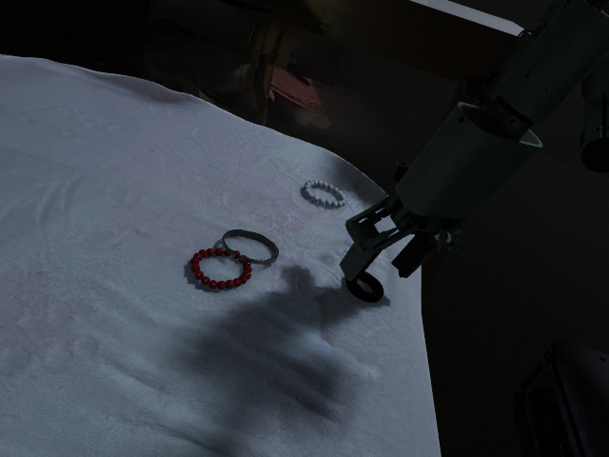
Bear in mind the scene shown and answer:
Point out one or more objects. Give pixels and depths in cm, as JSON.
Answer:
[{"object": "metal cuff bangle", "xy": [276, 251], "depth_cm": 53.3}, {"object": "thick dark ring", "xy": [377, 296], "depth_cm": 52.2}, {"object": "light grey bead bracelet", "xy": [313, 196], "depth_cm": 68.0}, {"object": "red bead bracelet", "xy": [205, 280], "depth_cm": 45.9}]

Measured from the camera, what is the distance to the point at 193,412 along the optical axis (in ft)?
1.149

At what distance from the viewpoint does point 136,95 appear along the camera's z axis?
82.7 cm

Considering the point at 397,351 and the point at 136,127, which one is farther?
the point at 136,127

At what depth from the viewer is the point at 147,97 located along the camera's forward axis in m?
0.832

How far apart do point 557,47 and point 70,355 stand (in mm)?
421

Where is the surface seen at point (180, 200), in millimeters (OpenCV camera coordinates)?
(-150, -34, 586)

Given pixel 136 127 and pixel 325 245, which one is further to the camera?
pixel 136 127

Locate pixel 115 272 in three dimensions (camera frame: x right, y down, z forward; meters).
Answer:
(-0.172, 0.040, 0.444)

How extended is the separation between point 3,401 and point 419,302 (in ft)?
1.566

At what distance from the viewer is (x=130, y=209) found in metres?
0.527

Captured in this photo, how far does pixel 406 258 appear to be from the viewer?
53.4 centimetres

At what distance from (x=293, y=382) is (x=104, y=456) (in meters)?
0.149

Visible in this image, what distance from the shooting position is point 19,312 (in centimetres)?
37.7

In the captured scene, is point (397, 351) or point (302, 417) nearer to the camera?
point (302, 417)

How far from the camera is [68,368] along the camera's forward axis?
0.355 metres

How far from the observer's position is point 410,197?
16.65 inches

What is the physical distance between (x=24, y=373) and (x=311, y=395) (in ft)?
0.697
